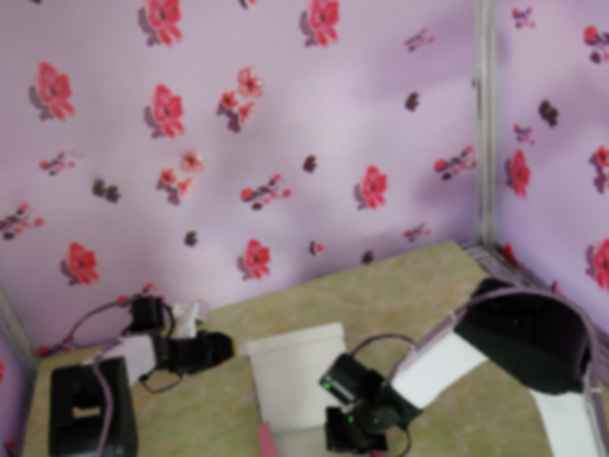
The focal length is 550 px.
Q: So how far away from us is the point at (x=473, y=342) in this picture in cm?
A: 66.0
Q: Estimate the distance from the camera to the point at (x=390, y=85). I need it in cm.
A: 125.7
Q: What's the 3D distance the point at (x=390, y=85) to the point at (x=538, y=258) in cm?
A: 52.7
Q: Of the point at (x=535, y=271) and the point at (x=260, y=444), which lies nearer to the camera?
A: point at (x=260, y=444)
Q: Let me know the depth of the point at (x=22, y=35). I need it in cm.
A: 98.3
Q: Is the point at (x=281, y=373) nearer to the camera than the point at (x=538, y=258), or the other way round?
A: point at (x=281, y=373)
